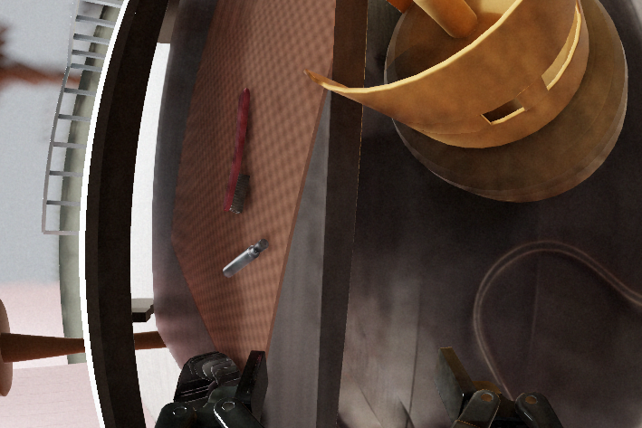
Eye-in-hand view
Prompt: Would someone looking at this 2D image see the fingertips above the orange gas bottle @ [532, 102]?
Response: No.

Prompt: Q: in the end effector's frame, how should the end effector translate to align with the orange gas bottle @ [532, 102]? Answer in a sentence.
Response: Lining the jaws up with the orange gas bottle requires a translation of 4.3 inches right and 5.5 inches up.

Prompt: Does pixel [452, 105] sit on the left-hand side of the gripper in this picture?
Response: No

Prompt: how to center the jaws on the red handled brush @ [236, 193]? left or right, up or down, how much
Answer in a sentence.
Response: Before approaching the red handled brush, the arm must first move 3.8 inches left and 2.6 inches up.

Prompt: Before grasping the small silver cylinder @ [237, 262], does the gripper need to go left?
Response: Yes

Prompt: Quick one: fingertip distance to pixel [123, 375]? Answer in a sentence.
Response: The distance from the fingertips to pixel [123, 375] is 8.8 inches.

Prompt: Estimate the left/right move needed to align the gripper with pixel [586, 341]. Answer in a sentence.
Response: The left-right offset of pixel [586, 341] with respect to the end effector is 11.7 inches right.

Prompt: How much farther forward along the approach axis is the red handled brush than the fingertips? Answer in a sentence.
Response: Looking down the gripper's axis, the fingertips are behind the red handled brush by 6.1 inches.

